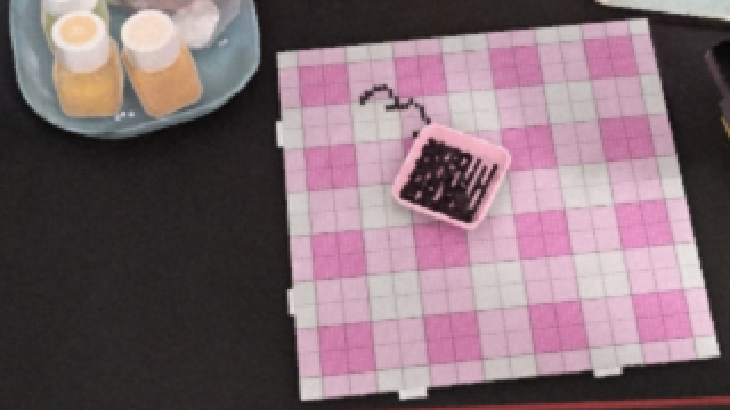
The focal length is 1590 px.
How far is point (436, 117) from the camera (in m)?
0.87
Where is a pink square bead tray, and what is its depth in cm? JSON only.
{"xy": [491, 153], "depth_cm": 85.3}
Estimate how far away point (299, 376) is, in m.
0.80
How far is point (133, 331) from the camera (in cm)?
81.2
